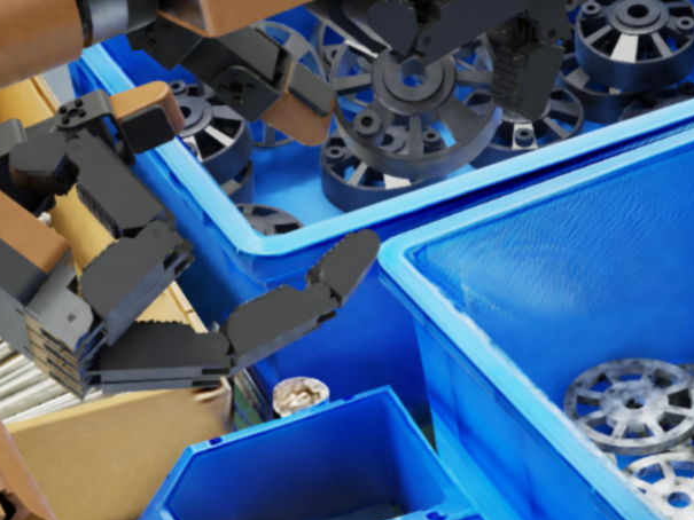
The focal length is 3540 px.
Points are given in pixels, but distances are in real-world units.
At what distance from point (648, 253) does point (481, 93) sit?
25.4 centimetres

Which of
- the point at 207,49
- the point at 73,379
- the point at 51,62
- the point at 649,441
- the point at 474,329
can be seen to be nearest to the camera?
the point at 51,62

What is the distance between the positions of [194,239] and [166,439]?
0.142m

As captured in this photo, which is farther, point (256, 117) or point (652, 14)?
point (652, 14)

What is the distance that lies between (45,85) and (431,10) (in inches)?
24.87

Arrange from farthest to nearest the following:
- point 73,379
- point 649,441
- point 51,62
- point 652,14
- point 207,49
point 652,14 → point 649,441 → point 73,379 → point 207,49 → point 51,62

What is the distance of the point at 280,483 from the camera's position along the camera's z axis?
5.932ft

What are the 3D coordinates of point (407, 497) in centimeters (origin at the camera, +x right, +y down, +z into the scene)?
(3.1, 12.2, 181.8)

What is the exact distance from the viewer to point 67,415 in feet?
5.785

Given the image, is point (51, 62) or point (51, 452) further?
point (51, 452)

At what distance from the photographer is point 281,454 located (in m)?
1.797

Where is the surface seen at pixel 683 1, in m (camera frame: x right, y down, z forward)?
(0.198, -0.153, 2.093)

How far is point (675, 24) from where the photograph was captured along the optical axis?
2074 mm

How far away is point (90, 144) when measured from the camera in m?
1.531

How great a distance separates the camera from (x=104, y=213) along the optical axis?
1.524m

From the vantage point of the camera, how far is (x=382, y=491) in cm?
183.8

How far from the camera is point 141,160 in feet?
6.328

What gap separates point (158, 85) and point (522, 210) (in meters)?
0.230

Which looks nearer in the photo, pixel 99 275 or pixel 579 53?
pixel 99 275

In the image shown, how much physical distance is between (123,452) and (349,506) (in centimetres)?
12.7

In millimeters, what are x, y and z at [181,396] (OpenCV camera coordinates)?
(-83, 69, 1782)

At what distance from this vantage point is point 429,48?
1383 mm

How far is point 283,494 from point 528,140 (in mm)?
329
